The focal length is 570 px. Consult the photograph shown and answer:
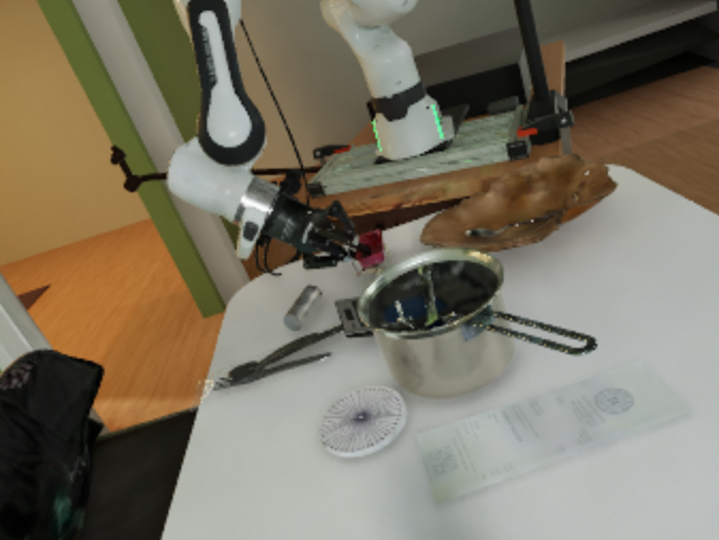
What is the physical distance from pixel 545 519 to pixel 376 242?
1.909 ft

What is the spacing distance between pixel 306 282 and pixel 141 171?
1.711 meters

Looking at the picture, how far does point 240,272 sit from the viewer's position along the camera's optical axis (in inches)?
108.60

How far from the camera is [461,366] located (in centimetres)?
61.9

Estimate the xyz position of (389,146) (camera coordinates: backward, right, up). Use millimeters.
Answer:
(-1259, 65, 284)

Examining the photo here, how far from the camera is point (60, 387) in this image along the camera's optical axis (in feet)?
3.446

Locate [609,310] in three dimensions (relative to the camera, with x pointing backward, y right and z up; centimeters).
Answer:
(-68.9, 29.4, -4.4)

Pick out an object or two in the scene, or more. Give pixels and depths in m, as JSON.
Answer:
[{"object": "brown wooden bowl", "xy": [540, 178], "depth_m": 0.965}, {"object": "grey plastic cutlery", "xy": [286, 355], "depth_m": 0.804}, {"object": "silver pot", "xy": [442, 353], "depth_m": 0.611}, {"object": "till receipt", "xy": [615, 404], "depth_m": 0.567}, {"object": "white round disc", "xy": [382, 406], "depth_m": 0.662}]

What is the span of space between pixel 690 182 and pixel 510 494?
227.6 centimetres

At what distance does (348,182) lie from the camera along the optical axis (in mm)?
1316

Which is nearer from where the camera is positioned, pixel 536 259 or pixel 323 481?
pixel 323 481

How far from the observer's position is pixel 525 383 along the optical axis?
0.633m

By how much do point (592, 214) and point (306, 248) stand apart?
0.460 meters

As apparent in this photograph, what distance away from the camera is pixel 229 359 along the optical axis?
0.882 metres

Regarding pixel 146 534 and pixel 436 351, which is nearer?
pixel 436 351

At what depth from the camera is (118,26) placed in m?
2.201

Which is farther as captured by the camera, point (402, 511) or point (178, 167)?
point (178, 167)

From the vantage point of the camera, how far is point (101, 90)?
7.440ft
